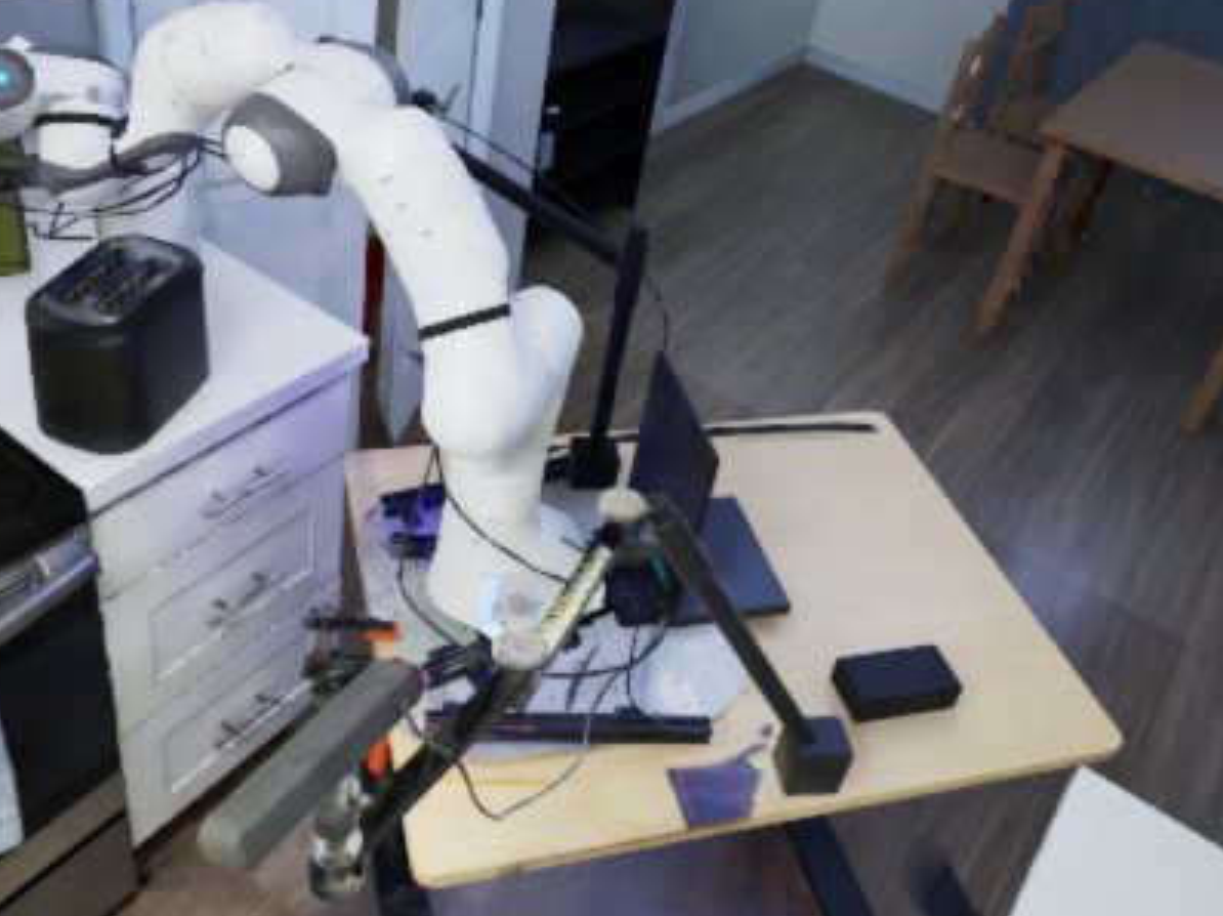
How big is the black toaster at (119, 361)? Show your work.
Actual size ≈ 28.4 cm
Opposite edges: (108, 237), (128, 451)
Size in pixels = √((128 − 108)² + (451 − 237)²) = 215 px
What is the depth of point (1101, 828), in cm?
124.7
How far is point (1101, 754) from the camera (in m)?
1.454
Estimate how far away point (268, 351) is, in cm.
169.8
